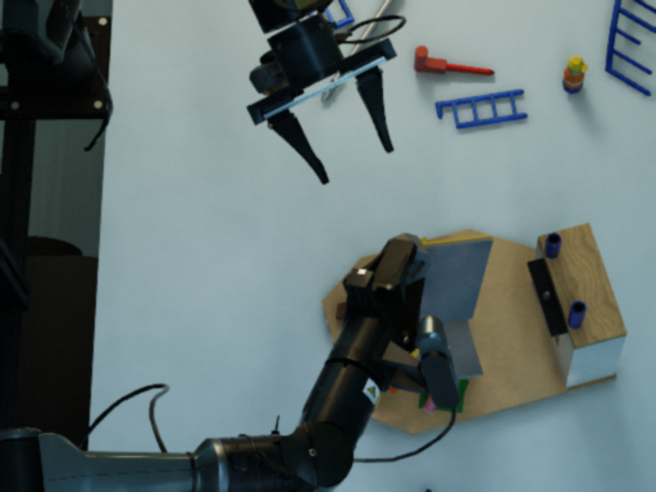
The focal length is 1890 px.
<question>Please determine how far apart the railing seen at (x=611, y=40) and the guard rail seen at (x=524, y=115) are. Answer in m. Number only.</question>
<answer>0.13</answer>
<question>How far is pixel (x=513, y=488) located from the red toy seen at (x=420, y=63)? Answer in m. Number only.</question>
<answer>0.48</answer>
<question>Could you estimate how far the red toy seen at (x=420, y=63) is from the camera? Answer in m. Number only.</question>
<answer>2.09</answer>
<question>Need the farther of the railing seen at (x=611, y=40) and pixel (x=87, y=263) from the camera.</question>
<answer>pixel (x=87, y=263)</answer>
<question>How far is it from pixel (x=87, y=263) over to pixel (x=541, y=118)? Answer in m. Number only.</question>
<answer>0.82</answer>
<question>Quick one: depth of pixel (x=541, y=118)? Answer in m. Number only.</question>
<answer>2.08</answer>
